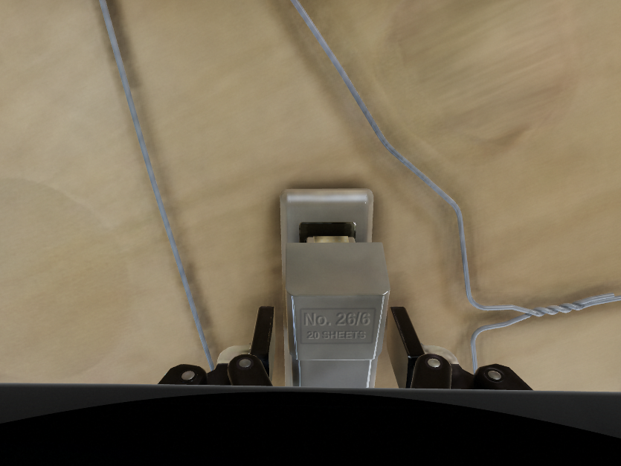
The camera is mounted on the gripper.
What is the Euclidean distance between the stapler at 355,289 and the thin wire at 579,306? Reply in plain English.
Answer: Straight line: 13 cm.
Compute the depth of the stapler at 355,289 in camera coordinates. Reply in plain English.
Answer: Roughly 14 cm from the viewpoint.
Looking at this photo, what's the depth of the surface at 132,17? Reply in plain English.
Answer: The camera is 16 cm from the surface at 132,17.
How far does the surface at 100,90 sit from the surface at 66,262? Reply in plain English.
Answer: Looks like 8 cm.
Check if the thin wire at 579,306 is closer to camera than the surface at 405,367. (Y/N)
Answer: N
Need depth of the surface at 66,262 from the camera. Reply in plain English.
Answer: It's roughly 20 cm from the lens.
I need to know: is the surface at 451,13 nearer the camera than the surface at 419,233 is? (Y/N)
Answer: Y
How far away from the viewer does the surface at 613,90 sit? Reply in plain English.
Answer: 18 cm.
